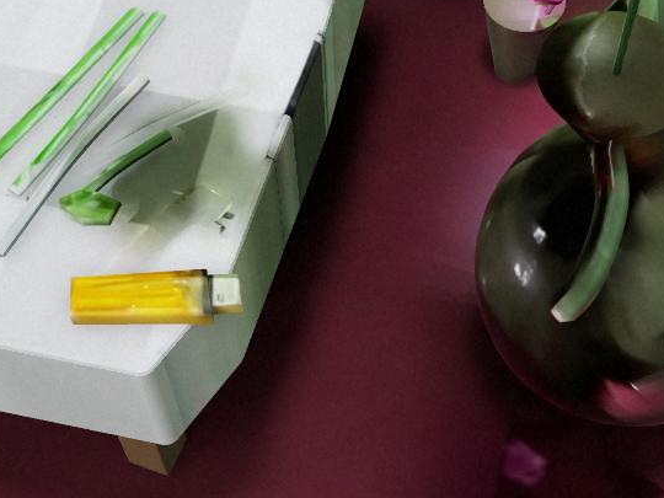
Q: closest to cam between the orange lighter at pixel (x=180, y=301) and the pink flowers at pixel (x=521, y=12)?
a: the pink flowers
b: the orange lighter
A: b
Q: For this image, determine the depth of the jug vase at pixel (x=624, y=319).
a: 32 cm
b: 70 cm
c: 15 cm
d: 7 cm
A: b
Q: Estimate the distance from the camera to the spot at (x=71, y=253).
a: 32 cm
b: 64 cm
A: b
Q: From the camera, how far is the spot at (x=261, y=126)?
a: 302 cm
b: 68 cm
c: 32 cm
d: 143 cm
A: b
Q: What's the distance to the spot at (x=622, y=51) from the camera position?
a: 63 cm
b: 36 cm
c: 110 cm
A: a
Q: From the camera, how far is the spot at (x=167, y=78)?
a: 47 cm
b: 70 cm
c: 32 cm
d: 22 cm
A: b
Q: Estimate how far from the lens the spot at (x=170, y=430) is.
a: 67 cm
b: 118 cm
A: a
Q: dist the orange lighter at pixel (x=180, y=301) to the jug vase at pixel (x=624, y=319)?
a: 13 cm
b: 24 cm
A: b
